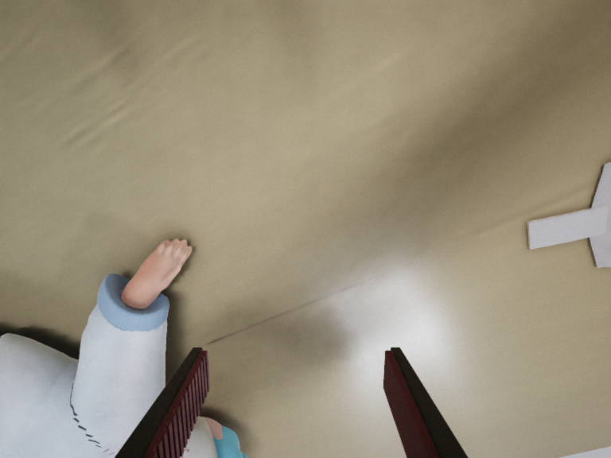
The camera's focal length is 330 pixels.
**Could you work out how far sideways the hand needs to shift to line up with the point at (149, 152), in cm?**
10.1 cm to the left.

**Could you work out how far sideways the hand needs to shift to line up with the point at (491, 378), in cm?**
20.1 cm to the right.

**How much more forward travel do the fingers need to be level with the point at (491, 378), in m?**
0.150 m.

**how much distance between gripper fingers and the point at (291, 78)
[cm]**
15.9 cm.

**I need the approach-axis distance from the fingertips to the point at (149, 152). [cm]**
6.9 cm.

